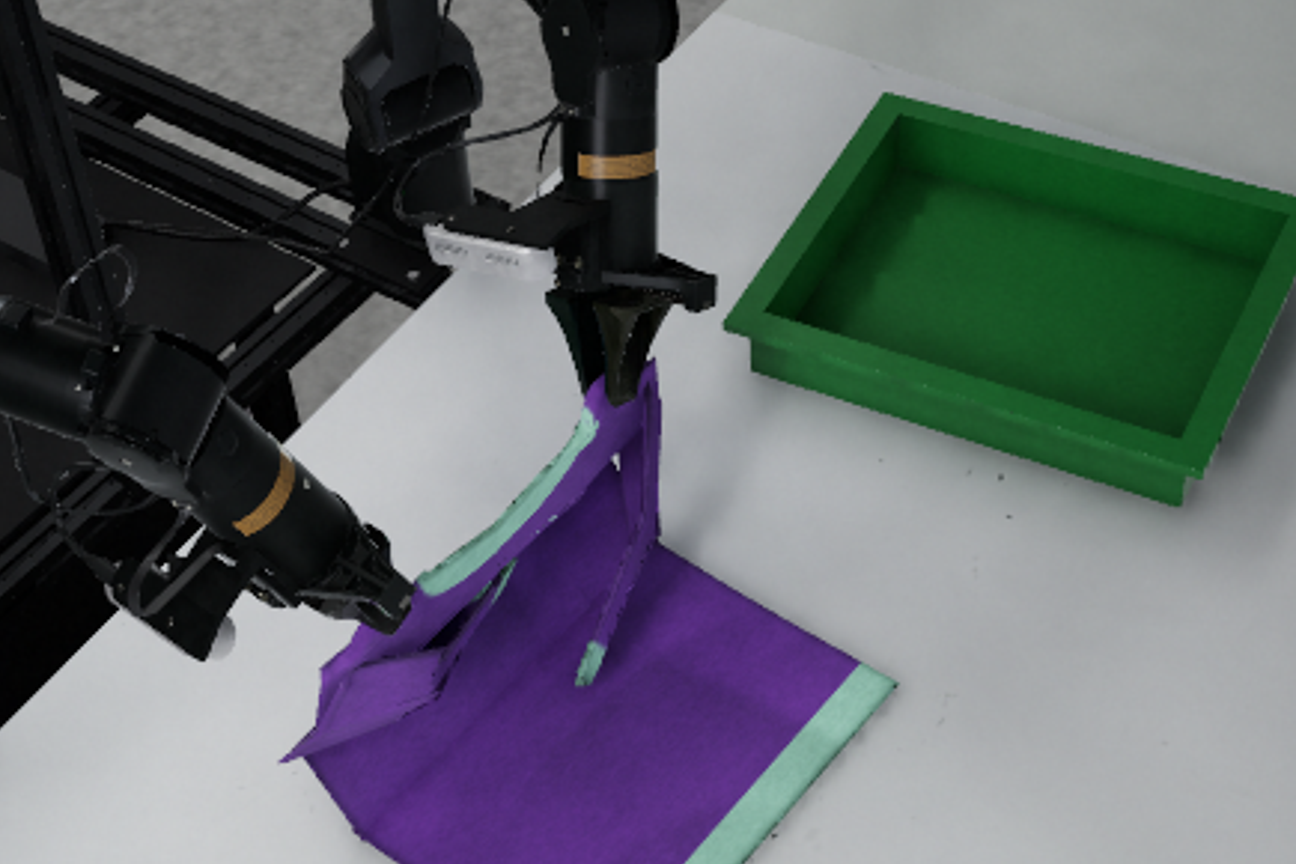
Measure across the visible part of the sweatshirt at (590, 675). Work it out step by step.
Real size ≈ 25.6 cm
Opposite edges: (456, 550), (765, 838)
Size in pixels = √((765 - 456)² + (838 - 550)²) = 422 px
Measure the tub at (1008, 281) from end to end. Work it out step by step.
Real size ≈ 34.4 cm
Opposite edges: (801, 211), (1260, 358)
Size in pixels = √((1260 - 801)² + (358 - 211)²) = 482 px
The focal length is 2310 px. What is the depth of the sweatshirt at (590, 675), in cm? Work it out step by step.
Distance from the camera = focal length · real size / size in pixels = 2310 · 25.6 / 422 = 140.1 cm
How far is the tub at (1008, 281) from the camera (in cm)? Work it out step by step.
Distance from the camera = focal length · real size / size in pixels = 2310 · 34.4 / 482 = 164.9 cm
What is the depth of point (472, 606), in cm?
145.2
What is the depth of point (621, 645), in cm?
150.5
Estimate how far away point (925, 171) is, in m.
1.825
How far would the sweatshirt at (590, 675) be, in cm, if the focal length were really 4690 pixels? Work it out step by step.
Distance from the camera = focal length · real size / size in pixels = 4690 · 25.6 / 422 = 284.5 cm
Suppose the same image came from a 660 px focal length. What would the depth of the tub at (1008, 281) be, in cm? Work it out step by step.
Distance from the camera = focal length · real size / size in pixels = 660 · 34.4 / 482 = 47.1 cm
